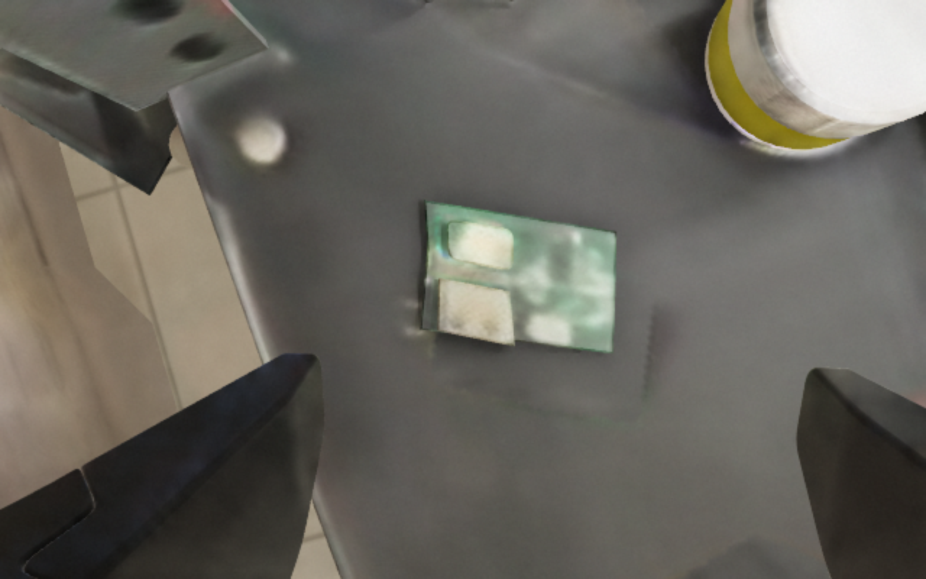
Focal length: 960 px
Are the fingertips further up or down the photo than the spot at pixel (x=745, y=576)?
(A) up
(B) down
A
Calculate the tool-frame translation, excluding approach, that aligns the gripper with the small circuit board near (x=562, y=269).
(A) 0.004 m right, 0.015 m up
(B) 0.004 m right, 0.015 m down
B
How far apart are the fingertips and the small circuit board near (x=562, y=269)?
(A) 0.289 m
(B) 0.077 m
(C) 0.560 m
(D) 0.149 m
B
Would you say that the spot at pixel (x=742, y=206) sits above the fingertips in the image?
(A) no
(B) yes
B
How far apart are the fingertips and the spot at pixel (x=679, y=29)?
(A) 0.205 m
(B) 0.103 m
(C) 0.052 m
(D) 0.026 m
B
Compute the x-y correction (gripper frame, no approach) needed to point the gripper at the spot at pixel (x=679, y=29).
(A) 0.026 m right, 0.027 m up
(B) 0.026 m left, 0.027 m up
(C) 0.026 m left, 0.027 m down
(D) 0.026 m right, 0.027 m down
A
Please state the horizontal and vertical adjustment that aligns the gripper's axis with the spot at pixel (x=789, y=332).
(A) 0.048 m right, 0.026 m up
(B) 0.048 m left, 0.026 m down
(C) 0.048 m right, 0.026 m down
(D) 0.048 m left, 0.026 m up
C
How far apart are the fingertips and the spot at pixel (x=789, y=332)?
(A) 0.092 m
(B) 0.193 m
A
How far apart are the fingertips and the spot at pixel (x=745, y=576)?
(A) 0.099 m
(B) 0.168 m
A
